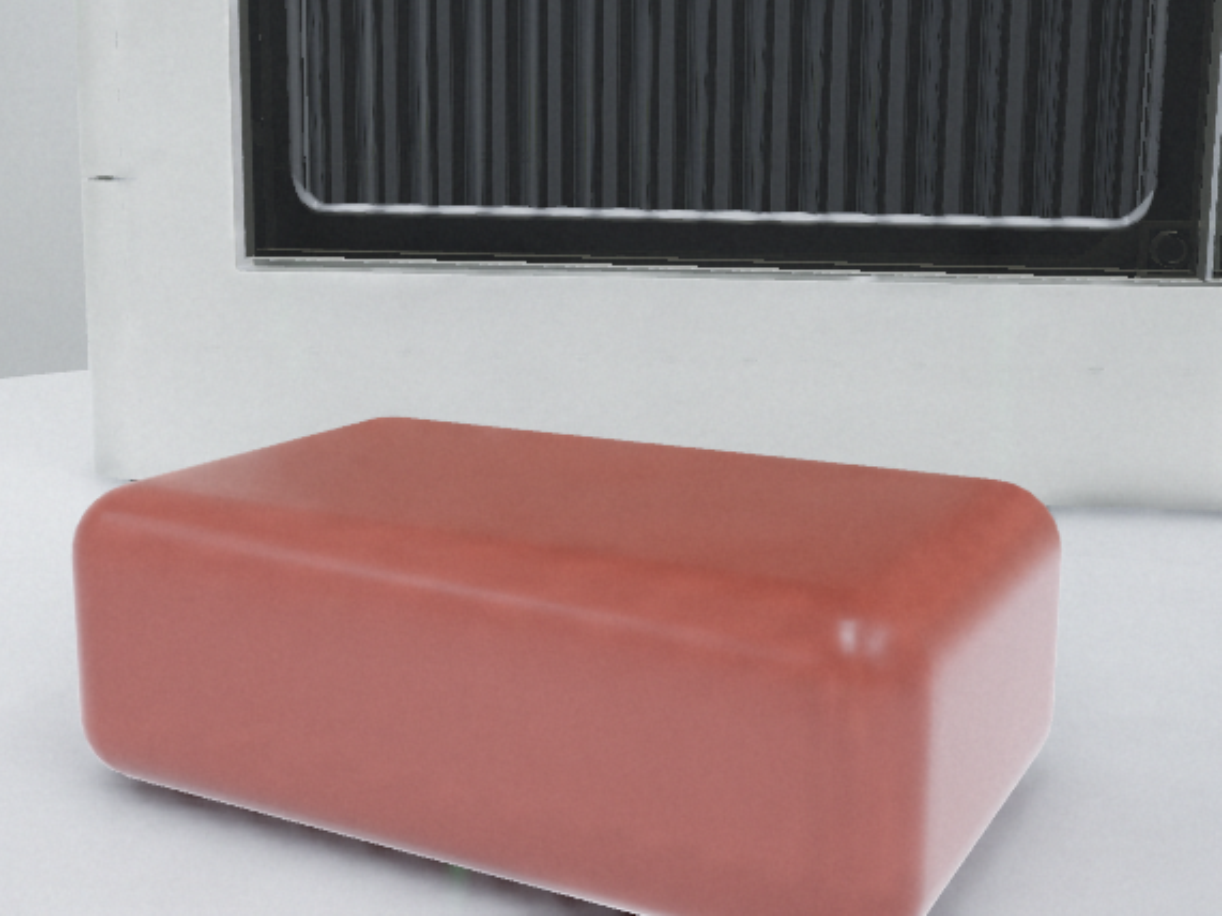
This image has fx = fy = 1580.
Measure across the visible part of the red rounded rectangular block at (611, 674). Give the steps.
Real span: about 10.6 cm
Edge pixels: (74, 618), (1050, 721)
Apparent span = sqrt((1050 - 74)^2 + (721 - 618)^2) = 981 px
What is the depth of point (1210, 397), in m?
0.311
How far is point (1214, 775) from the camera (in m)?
0.187
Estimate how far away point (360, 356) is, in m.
0.333
